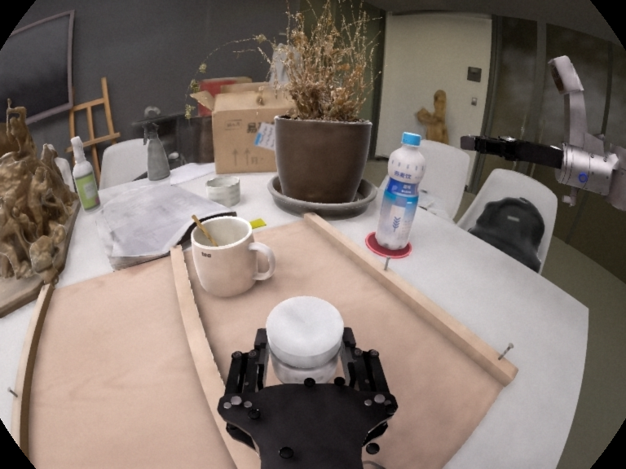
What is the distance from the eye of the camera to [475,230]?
33.82 inches

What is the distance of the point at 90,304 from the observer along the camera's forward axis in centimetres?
26.1

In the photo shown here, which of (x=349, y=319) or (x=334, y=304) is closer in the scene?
(x=349, y=319)

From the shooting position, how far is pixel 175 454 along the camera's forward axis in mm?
135

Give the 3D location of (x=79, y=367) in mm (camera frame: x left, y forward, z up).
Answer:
(281, 175, -160)

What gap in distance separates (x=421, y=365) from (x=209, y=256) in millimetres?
277

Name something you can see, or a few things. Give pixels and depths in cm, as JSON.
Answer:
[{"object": "white mug", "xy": [223, 277], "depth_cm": 29.4}, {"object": "red round coaster", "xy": [372, 240], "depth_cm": 46.3}, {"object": "plastic drink bottle", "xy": [403, 196], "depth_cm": 38.0}, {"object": "plant pot", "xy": [335, 150], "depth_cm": 47.1}]

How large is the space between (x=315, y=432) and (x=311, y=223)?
412mm

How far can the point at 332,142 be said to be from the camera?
1.516ft

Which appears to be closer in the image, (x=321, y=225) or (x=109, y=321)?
(x=109, y=321)

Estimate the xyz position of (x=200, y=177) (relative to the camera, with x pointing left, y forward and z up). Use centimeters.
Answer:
(37.0, 75.0, 18.9)

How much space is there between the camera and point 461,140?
269 millimetres

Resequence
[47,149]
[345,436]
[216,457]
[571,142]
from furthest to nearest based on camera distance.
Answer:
[47,149]
[571,142]
[216,457]
[345,436]

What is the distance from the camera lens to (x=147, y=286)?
0.315 m

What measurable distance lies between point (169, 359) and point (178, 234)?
24.5 centimetres

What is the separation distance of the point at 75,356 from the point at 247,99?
0.768m

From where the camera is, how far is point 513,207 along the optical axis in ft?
2.692

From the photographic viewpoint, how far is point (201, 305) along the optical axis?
0.979 feet
